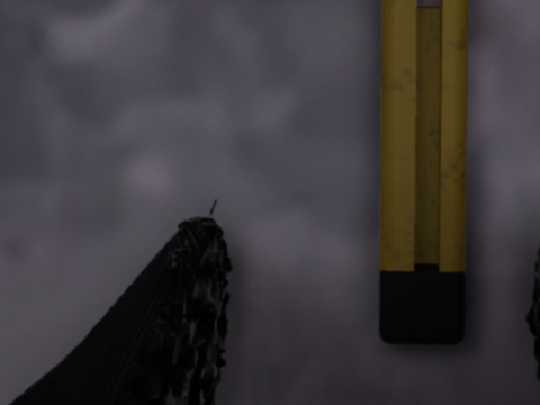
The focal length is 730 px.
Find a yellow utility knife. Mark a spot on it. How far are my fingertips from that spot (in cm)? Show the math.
Where the fingertips would meet: pixel (378, 246), depth ~ 10.9 cm
Yellow utility knife: pixel (433, 147), depth ~ 11.8 cm
Ahead = object depth - fingertip depth = 11.8 - 10.9 = 0.9 cm
Right of the fingertips ~ 0.9 cm
Down from the fingertips ~ -1.5 cm
Total distance = sqrt(ahead**2 + right**2 + down**2) = sqrt(0.9**2 + 0.9**2 + (-1.5)**2) = 2.0 cm
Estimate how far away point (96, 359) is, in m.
0.072
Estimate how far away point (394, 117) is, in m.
0.115
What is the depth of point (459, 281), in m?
0.115
